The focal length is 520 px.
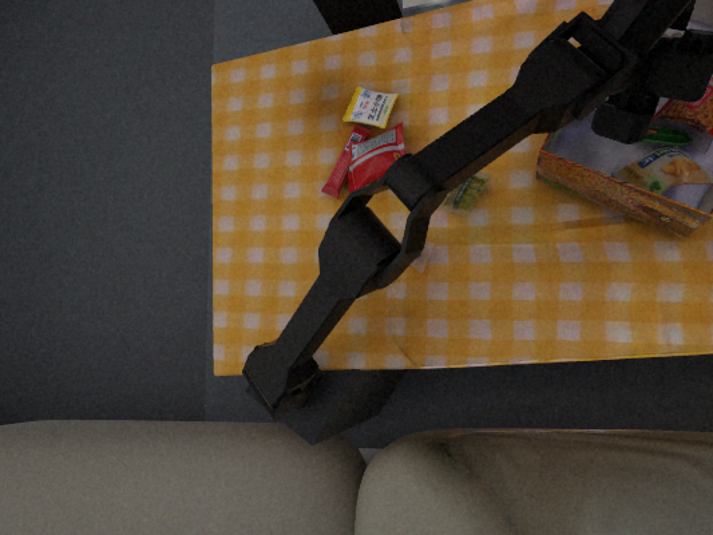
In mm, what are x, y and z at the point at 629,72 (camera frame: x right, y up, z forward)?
(256, 182, 490)

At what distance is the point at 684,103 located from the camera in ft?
2.15

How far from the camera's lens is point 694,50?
0.55m

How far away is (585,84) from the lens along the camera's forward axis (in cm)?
47.5

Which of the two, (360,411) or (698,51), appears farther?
(360,411)

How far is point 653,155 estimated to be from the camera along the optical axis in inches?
25.91

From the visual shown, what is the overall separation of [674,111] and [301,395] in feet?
1.97

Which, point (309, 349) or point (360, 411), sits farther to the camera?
point (360, 411)

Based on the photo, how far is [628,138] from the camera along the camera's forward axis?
2.064ft

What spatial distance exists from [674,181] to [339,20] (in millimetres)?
676

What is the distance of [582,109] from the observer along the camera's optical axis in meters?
0.49

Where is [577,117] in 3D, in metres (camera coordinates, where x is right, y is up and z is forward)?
(0.211, 0.143, 0.499)

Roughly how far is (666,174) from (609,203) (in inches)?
3.16

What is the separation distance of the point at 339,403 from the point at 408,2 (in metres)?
1.00

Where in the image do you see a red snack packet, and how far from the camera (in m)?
(359, 133), 0.832 m

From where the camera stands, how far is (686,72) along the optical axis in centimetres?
54.3

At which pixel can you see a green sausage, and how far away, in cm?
(670, 138), 68.4 cm

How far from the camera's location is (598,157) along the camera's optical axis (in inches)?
28.71

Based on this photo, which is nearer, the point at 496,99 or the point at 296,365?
the point at 496,99
